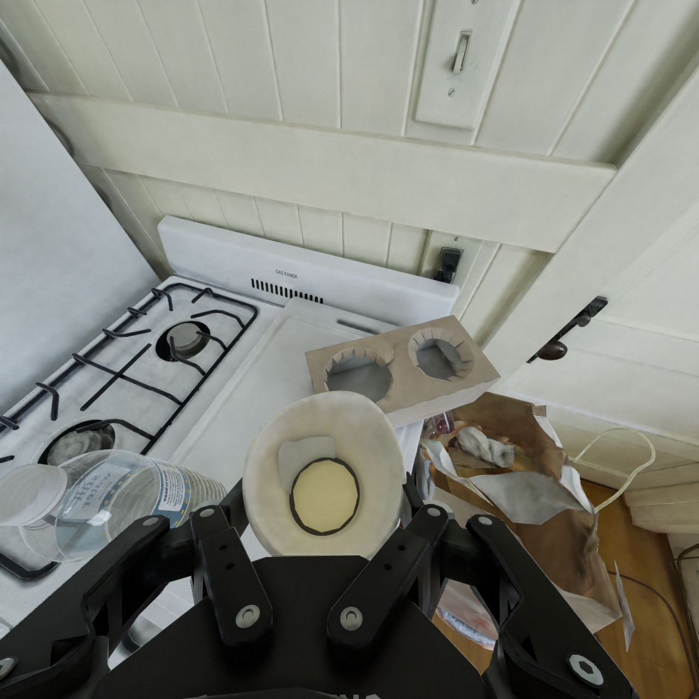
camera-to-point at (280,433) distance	0.166 meters
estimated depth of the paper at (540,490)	0.445 meters
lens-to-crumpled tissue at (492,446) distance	0.526 meters
